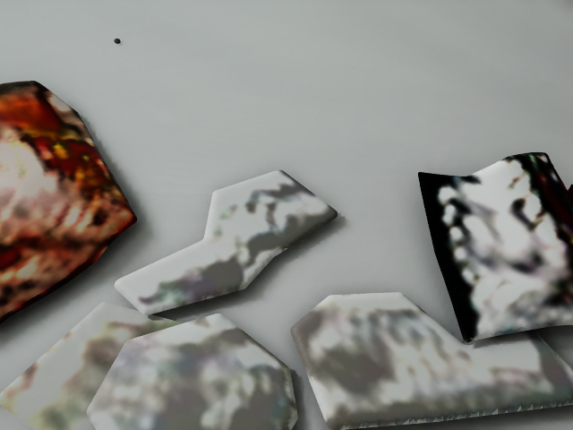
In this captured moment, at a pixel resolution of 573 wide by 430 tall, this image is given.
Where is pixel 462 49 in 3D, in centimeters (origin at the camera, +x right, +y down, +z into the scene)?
(13.9, -13.0, 43.4)

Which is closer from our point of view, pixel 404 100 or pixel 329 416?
pixel 329 416

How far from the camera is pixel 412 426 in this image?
10.39 inches

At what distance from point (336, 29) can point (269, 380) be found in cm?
29.9

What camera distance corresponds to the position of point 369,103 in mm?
398

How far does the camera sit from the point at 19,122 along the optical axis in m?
0.364

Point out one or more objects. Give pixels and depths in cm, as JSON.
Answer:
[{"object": "silvery-white wrapper", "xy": [219, 269], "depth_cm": 30.9}, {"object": "flat white packet", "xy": [355, 372], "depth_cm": 27.1}]

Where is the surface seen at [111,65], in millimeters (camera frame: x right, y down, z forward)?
(-135, -115, 424)

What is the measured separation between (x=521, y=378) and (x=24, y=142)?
320 mm

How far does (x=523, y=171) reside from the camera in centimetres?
31.4

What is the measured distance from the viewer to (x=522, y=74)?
0.415 meters

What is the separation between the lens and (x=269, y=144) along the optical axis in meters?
0.374

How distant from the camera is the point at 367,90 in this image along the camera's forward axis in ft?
1.333

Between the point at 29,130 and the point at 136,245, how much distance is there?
0.113 metres

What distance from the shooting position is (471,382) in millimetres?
267

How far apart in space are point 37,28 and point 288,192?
27.3cm

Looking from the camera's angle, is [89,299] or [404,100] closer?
[89,299]

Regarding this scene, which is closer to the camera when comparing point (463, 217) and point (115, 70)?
point (463, 217)
